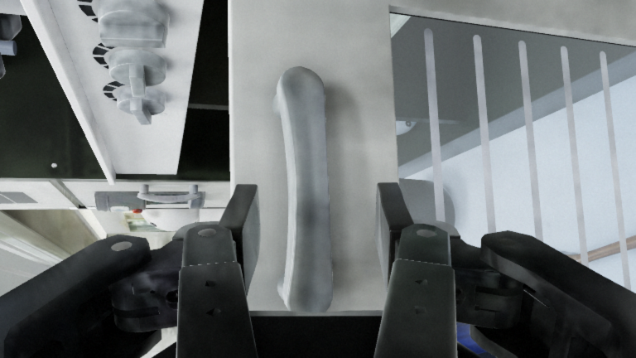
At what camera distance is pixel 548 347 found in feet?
0.34

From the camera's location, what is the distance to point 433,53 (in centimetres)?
24.7

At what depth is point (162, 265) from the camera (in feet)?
0.36

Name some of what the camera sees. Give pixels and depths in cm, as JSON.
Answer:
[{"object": "stove knob", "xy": [144, 62], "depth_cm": 34.5}]

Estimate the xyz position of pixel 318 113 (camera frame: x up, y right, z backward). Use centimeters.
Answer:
(2.6, 0.0, -18.4)

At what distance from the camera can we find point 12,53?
23.16 inches

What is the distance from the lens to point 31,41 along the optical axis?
72.1 cm

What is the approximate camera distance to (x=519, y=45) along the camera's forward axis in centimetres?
26.8

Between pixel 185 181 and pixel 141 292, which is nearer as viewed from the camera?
pixel 141 292

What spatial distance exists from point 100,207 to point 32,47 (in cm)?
28.1

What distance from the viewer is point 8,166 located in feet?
2.21

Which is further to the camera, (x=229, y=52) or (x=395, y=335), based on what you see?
(x=229, y=52)

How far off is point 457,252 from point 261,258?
0.337ft

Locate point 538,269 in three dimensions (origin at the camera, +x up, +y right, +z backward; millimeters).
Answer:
(-19, 46, -96)

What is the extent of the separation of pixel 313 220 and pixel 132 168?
0.59 m

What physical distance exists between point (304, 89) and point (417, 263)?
0.11 m

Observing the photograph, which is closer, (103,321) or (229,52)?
(103,321)

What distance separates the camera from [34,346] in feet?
0.27
